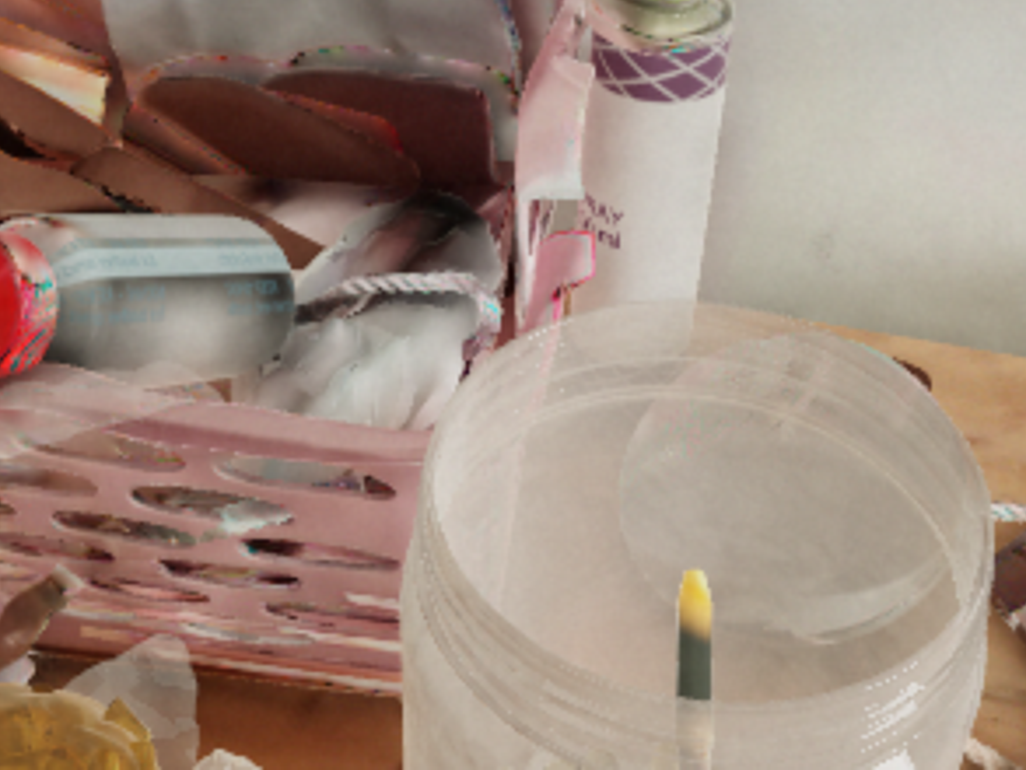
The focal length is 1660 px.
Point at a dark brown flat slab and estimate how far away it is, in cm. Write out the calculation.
Position in the image: (194, 117)
Edge pixels: (123, 119), (363, 134)
Apparent size = √((363 - 123)² + (134 - 119)²) = 240 px
True size ≈ 9.5 cm
Depth = focal length · true size / apparent size = 1660 · 9.5 / 240 = 65.7 cm
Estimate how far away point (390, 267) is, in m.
0.56
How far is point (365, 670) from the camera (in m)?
0.50
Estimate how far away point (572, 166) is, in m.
0.47
